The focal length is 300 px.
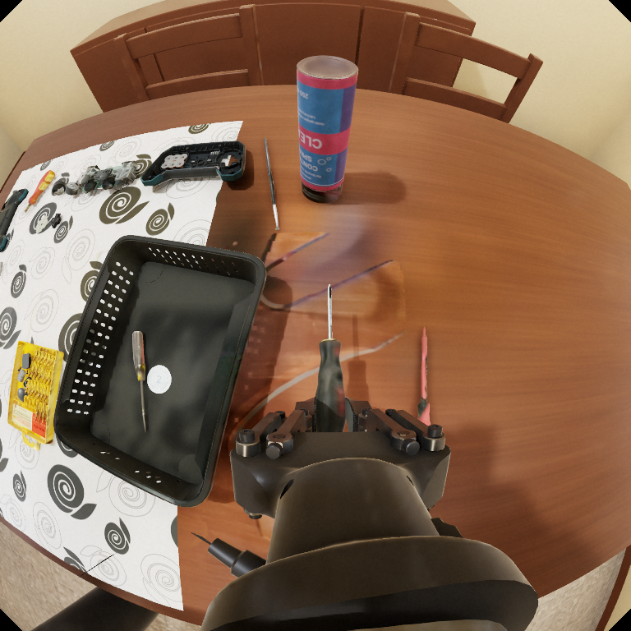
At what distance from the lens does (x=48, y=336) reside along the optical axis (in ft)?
0.979

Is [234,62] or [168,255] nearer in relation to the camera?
[168,255]

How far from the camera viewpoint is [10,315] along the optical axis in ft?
1.002

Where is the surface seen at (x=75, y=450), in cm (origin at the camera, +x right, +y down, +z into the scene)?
(-24.3, 13.7, 21.0)

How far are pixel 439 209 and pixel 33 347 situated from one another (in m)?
0.611

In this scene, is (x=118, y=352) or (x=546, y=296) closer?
(x=118, y=352)

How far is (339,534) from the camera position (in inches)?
1.96

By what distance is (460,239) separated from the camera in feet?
1.139

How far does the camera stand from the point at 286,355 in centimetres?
30.1

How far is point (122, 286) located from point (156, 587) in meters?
0.373

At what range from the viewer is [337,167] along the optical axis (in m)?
0.296

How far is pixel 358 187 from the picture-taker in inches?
14.45

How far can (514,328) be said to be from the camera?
31.3 cm

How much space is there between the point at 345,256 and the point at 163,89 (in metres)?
0.822

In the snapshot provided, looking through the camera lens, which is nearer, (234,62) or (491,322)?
(491,322)

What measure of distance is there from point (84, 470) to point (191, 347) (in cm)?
22.2

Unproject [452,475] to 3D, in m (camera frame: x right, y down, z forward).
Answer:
(0.147, 0.171, 0.263)
